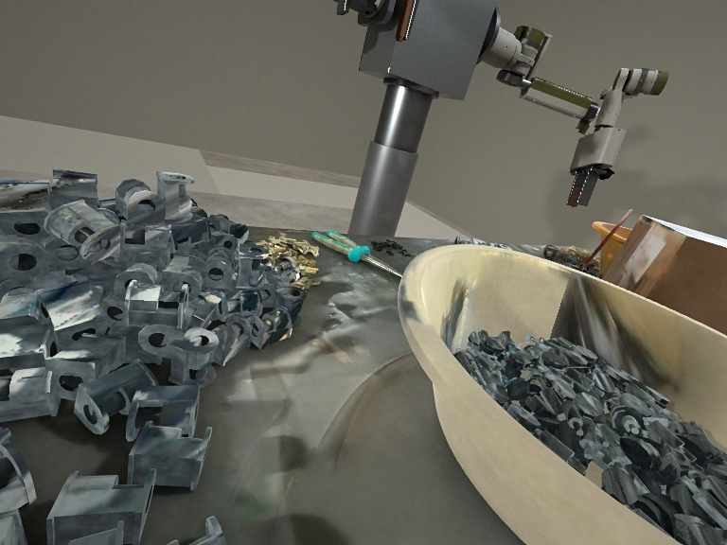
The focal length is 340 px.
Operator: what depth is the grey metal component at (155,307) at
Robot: About 249 millimeters
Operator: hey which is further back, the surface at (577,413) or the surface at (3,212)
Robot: The surface at (577,413)
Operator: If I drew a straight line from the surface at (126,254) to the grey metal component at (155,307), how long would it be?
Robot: About 75 millimeters
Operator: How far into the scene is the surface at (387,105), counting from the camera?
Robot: About 960 millimeters
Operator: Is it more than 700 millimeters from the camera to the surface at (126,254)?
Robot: No
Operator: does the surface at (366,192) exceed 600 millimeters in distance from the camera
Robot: Yes
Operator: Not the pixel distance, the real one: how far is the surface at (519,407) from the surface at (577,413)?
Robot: About 46 millimeters
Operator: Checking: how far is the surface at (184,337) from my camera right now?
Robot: About 265 millimeters
